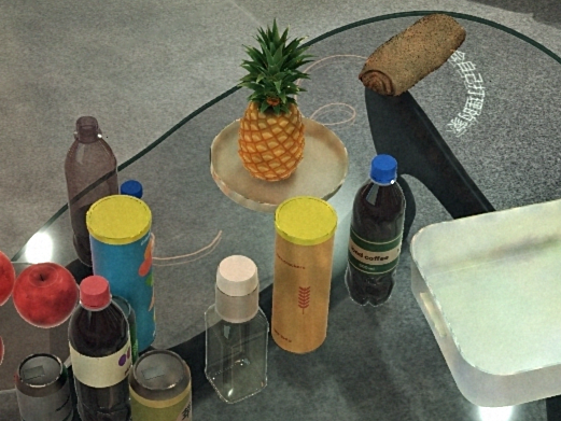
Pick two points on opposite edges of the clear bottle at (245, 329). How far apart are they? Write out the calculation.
Physical span ≈ 7.3 cm
Edge pixels: (205, 329), (268, 329)
Span in pixels = 268 - 205 = 63 px
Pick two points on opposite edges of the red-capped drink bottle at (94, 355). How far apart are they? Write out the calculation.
Physical span ≈ 6.3 cm
Edge pixels: (71, 359), (131, 351)
Span in pixels = √((131 - 71)² + (359 - 351)²) = 61 px
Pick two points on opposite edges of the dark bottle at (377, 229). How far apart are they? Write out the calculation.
Physical span ≈ 6.3 cm
Edge pixels: (350, 226), (402, 233)
Span in pixels = √((402 - 350)² + (233 - 226)²) = 52 px
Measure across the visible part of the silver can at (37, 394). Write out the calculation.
Physical span ≈ 5.7 cm
Edge pixels: (17, 398), (69, 390)
Span in pixels = √((69 - 17)² + (398 - 390)²) = 53 px
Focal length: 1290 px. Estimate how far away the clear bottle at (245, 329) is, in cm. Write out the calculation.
Depth = focal length · physical span / span in pixels = 1290 · 7.3 / 63 = 149.5 cm
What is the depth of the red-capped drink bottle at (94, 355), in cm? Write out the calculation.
Depth = focal length · physical span / span in pixels = 1290 · 6.3 / 61 = 133.2 cm
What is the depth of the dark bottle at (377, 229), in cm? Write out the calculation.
Depth = focal length · physical span / span in pixels = 1290 · 6.3 / 52 = 156.3 cm
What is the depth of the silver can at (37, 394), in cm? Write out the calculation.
Depth = focal length · physical span / span in pixels = 1290 · 5.7 / 53 = 138.7 cm
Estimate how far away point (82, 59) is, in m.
2.555
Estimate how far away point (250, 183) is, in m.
1.764
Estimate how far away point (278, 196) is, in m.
1.750
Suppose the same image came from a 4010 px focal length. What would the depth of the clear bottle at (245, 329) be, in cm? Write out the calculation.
Depth = focal length · physical span / span in pixels = 4010 · 7.3 / 63 = 464.7 cm
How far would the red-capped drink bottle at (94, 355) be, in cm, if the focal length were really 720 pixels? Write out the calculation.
Depth = focal length · physical span / span in pixels = 720 · 6.3 / 61 = 74.4 cm
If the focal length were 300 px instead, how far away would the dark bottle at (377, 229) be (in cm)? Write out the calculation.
Depth = focal length · physical span / span in pixels = 300 · 6.3 / 52 = 36.3 cm
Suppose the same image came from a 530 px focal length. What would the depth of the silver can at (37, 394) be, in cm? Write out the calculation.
Depth = focal length · physical span / span in pixels = 530 · 5.7 / 53 = 57.0 cm
